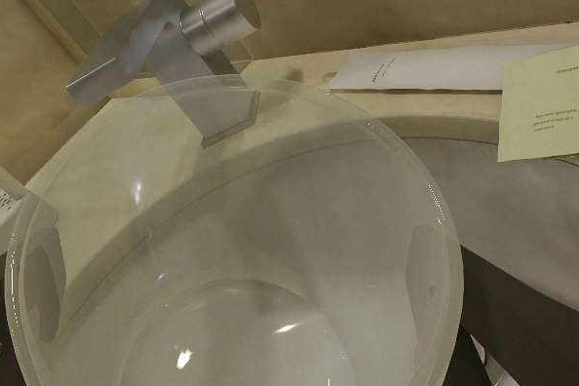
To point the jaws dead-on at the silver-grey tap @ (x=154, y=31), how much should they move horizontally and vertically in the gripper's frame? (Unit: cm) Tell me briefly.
Shift 5.3 centimeters to the left and 5.6 centimeters down.
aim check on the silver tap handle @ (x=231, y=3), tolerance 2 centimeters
No
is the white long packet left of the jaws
No
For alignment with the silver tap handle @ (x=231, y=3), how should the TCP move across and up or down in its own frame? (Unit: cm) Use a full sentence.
The gripper should go 0.1 centimeters to the right and 4.5 centimeters down.
